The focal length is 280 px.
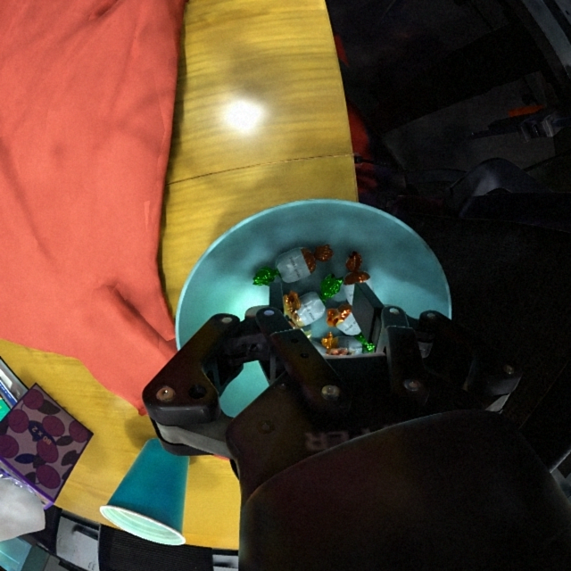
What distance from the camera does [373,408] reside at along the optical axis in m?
0.07

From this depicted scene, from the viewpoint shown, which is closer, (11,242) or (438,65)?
(11,242)

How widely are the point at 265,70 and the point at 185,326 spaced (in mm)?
185

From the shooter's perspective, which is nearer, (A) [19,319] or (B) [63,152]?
(B) [63,152]

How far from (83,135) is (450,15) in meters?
1.35

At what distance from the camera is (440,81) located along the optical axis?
341 mm

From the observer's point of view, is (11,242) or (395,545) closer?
(395,545)

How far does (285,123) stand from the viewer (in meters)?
0.17

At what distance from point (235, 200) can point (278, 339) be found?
129mm

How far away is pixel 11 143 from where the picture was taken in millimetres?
154

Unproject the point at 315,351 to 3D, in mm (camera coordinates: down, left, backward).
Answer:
(22, -10, -90)

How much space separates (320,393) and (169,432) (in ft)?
0.16

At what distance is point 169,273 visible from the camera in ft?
0.69

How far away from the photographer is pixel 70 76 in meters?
0.13

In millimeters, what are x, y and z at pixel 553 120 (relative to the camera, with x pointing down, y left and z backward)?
(-164, -266, -149)

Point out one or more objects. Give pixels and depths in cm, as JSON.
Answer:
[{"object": "mint", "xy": [298, 263], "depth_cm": 19.3}, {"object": "teal cup", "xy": [165, 479], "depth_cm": 23.0}, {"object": "purple tissue box", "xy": [46, 451], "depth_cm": 21.4}]

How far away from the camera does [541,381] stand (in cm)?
14.1

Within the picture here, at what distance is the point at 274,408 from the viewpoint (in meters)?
0.07
